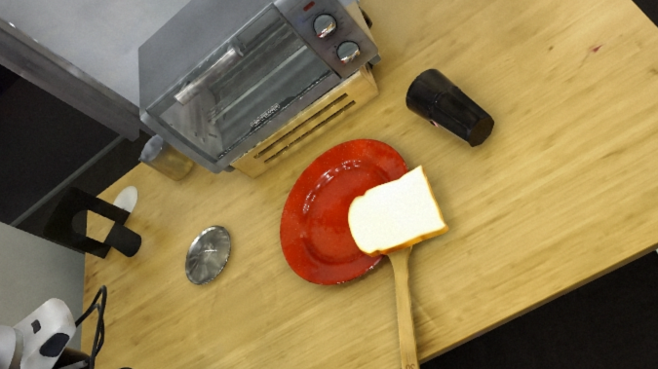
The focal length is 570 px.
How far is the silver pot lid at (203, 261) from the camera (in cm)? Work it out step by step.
True span ≈ 11.9 cm
Opposite edges: (193, 283), (222, 226)
Span in pixels = sqrt((222 - 193)^2 + (283 - 226)^2) = 64 px
Depth = focal length * true span / span in pixels = 570 * 11.9 / 64 = 106.0 cm
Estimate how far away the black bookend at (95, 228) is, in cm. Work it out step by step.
True span ≈ 11.9 cm
Opposite edges: (85, 252), (107, 202)
Span in pixels = sqrt((107 - 85)^2 + (252 - 202)^2) = 55 px
Depth = focal length * true span / span in pixels = 570 * 11.9 / 55 = 123.3 cm
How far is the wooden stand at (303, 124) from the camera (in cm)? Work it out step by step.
True span ≈ 30.9 cm
Opposite edges: (237, 170), (373, 77)
Span in pixels = sqrt((373 - 237)^2 + (170 - 77)^2) = 165 px
Depth = focal length * true span / span in pixels = 570 * 30.9 / 165 = 106.7 cm
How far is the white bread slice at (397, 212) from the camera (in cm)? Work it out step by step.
True span ≈ 13.3 cm
Opposite edges: (350, 231), (434, 198)
Span in pixels = sqrt((434 - 350)^2 + (231 - 198)^2) = 90 px
Depth = focal length * true span / span in pixels = 570 * 13.3 / 90 = 84.2 cm
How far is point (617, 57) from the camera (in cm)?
79.0
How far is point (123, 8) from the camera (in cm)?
128.7
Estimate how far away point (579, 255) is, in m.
0.708
